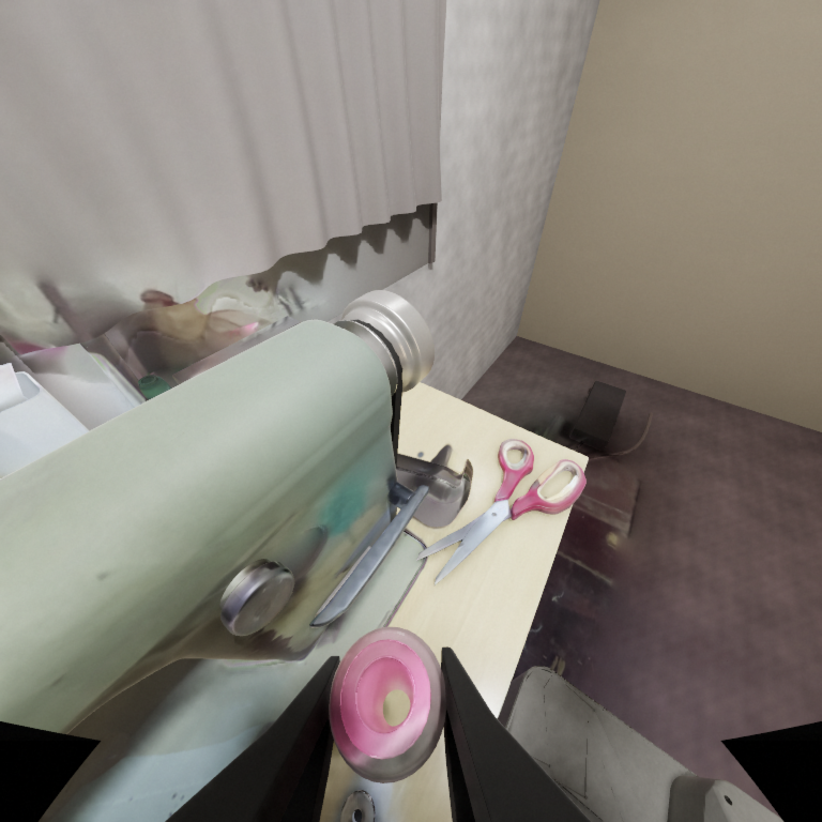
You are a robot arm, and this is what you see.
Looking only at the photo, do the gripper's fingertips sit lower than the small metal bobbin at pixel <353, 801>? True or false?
False
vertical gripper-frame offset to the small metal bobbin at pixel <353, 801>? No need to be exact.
Down by 18 centimetres
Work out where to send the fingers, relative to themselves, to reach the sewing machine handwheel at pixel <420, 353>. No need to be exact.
Right by 1 centimetre, up by 11 centimetres, forward by 15 centimetres
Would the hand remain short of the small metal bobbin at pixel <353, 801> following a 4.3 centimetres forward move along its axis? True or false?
True
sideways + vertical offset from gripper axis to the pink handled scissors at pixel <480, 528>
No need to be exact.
Right by 8 centimetres, down by 7 centimetres
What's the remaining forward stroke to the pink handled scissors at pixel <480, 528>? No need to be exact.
23 centimetres
